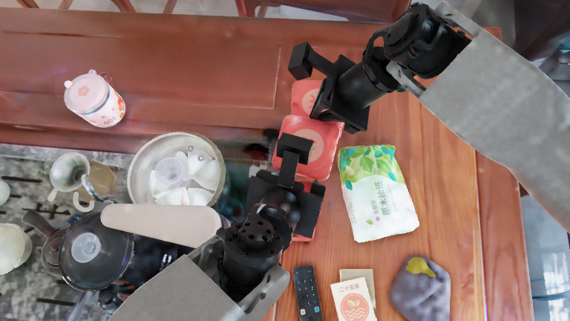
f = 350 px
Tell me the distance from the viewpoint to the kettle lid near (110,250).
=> About 50.5 cm.
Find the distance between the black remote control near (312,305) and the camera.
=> Roughly 56.1 cm.
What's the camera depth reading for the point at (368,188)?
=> The depth is 55.8 cm.
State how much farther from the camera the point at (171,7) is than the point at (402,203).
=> Just about 98.8 cm.
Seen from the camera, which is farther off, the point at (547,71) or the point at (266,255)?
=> The point at (547,71) is further away.
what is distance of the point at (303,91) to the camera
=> It's roughly 63.0 cm from the lens.
